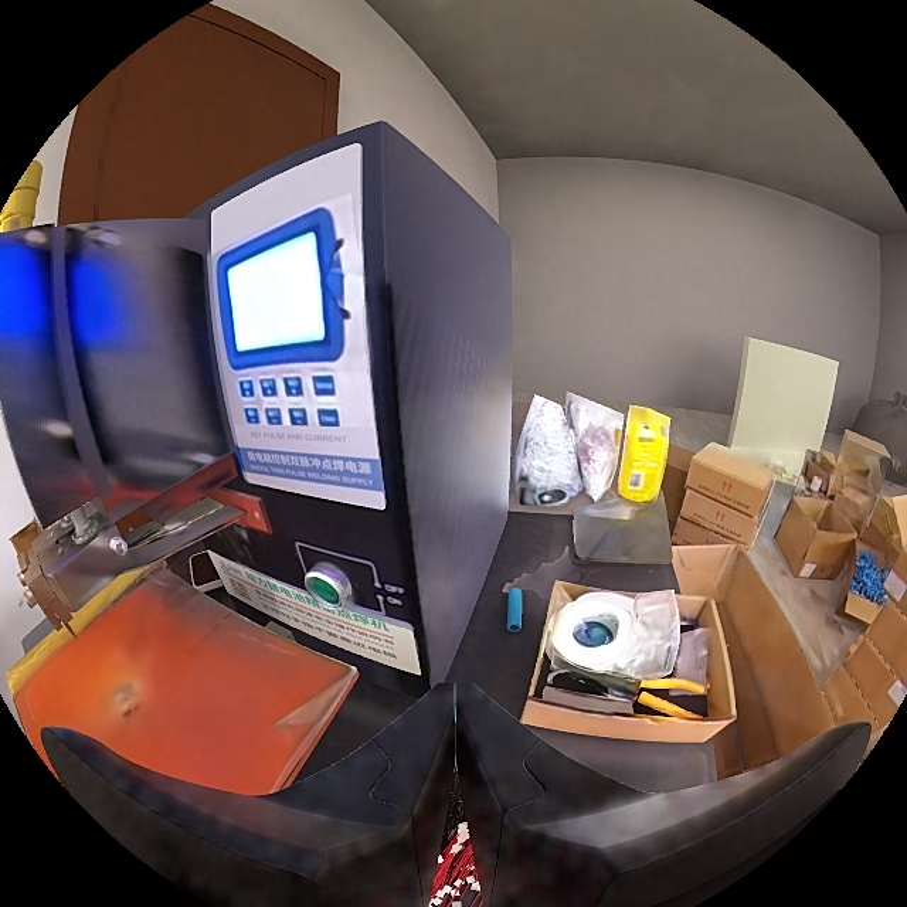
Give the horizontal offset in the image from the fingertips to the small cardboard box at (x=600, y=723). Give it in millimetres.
105 right

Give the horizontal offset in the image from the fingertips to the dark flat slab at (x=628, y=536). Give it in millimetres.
237 right

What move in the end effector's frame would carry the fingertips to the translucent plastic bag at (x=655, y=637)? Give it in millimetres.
166 right / 70 down / 170 forward

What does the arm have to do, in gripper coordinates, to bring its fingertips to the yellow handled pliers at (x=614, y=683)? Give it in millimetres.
125 right / 99 down / 157 forward

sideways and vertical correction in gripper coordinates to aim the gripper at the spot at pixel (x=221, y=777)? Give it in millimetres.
112 left / 92 down

